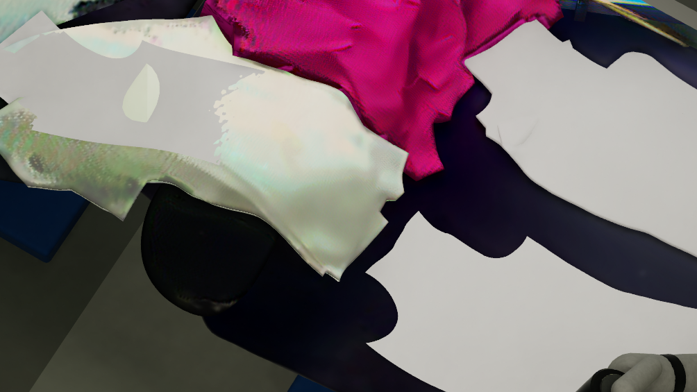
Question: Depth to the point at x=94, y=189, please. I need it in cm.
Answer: 432 cm

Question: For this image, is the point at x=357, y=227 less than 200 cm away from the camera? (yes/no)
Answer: No

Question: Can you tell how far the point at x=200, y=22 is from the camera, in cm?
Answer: 441 cm

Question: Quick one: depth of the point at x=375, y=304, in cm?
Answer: 437 cm

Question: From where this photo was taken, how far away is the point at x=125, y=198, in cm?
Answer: 428 cm

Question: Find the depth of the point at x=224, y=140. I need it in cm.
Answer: 426 cm

